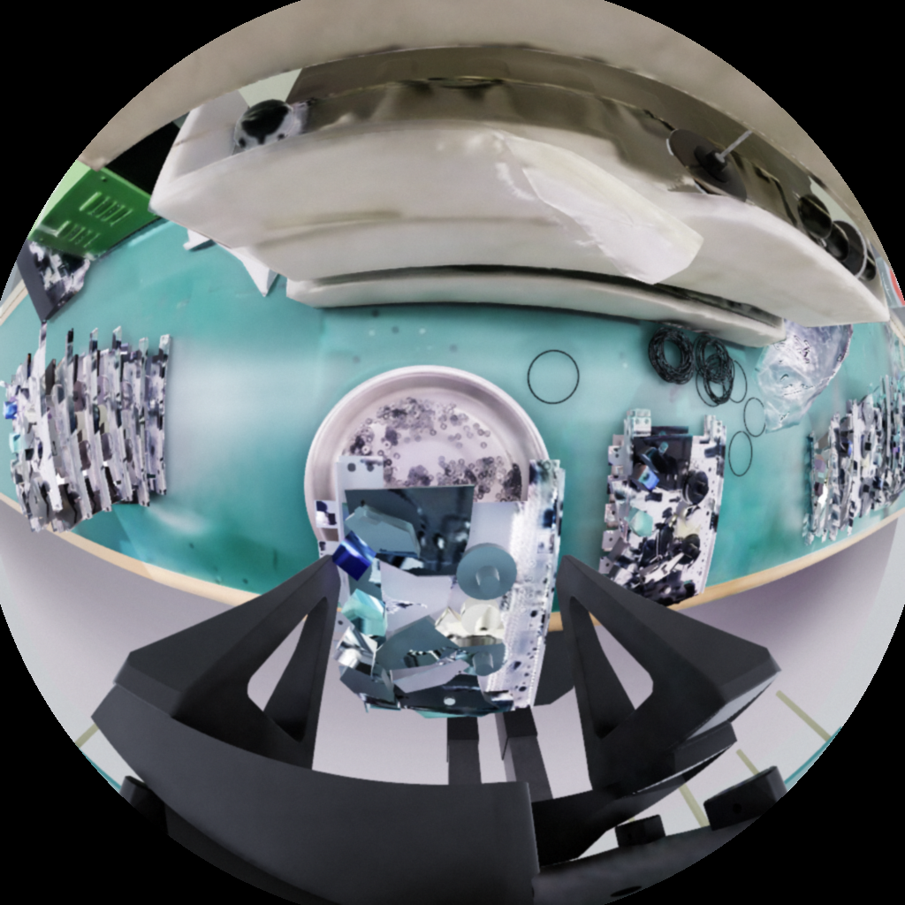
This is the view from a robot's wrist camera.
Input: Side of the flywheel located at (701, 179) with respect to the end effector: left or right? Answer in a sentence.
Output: Aligning the TCP with the flywheel located at (701, 179) requires a shift to the right.
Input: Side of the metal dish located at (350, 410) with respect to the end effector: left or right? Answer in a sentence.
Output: Aligning the TCP with the metal dish located at (350, 410) requires a shift to the left.
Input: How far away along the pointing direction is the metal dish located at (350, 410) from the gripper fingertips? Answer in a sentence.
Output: To be level with the metal dish located at (350, 410), the gripper must still advance 81 millimeters.
